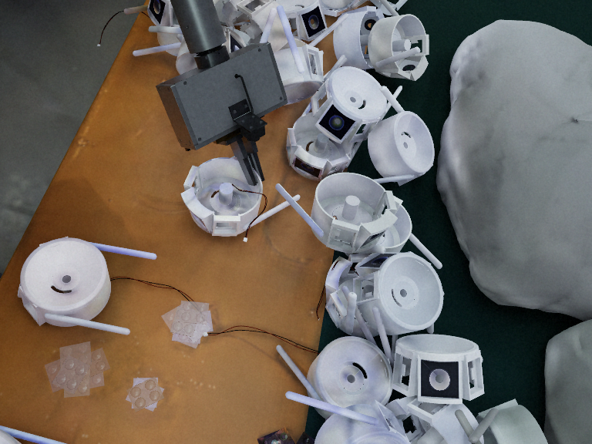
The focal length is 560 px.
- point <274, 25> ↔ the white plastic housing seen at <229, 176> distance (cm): 26
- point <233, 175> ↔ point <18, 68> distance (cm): 133
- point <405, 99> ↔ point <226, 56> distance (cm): 42
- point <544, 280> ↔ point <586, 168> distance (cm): 18
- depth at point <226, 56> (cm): 69
